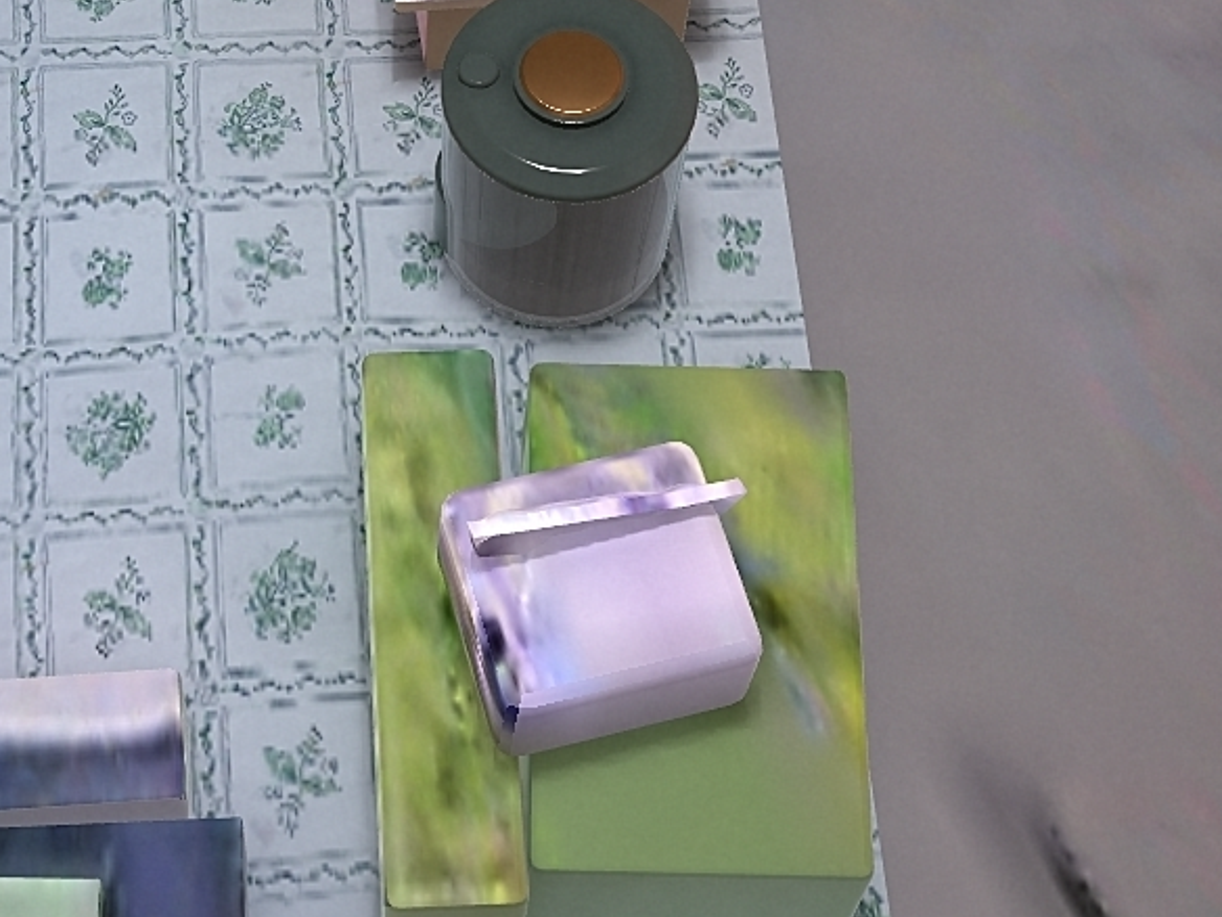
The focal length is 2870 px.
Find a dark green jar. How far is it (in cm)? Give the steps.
Position in the image: (568, 88)
Endpoints: (441, 144), (683, 165)
Size in the image = √((683 − 441)² + (165 − 144)²) = 243 px
True size ≈ 12.4 cm
Depth = focal length × true size / size in the image = 2870 × 12.4 / 243 = 146.5 cm
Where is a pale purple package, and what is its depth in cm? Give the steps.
Position in the image: (545, 570)
Endpoints: (458, 630), (734, 564)
Size in the image = √((734 − 458)² + (630 − 564)²) = 284 px
True size ≈ 13.1 cm
Depth = focal length × true size / size in the image = 2870 × 13.1 / 284 = 132.4 cm
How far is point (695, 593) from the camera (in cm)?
131.5
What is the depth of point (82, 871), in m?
1.333
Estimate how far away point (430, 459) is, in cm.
141.0
